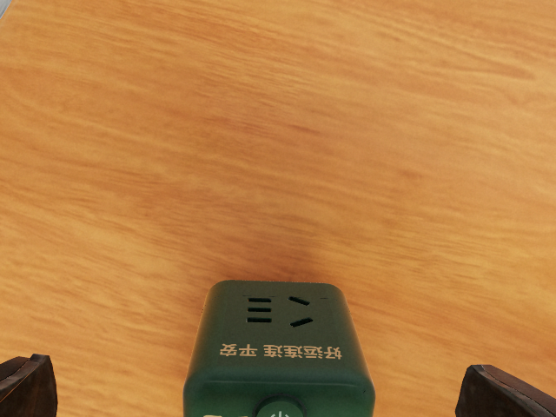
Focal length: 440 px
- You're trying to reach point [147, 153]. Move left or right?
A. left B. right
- A
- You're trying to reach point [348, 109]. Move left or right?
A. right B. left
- A
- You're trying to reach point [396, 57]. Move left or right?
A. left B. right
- B
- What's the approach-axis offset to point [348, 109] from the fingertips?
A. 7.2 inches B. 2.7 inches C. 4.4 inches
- A
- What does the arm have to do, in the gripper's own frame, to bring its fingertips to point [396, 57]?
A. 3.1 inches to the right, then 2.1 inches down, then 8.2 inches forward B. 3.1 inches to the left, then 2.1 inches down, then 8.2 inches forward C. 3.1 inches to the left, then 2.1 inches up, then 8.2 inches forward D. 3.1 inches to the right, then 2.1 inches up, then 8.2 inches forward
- D
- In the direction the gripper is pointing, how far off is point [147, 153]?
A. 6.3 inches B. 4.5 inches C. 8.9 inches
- A
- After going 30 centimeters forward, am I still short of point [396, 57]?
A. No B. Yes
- A
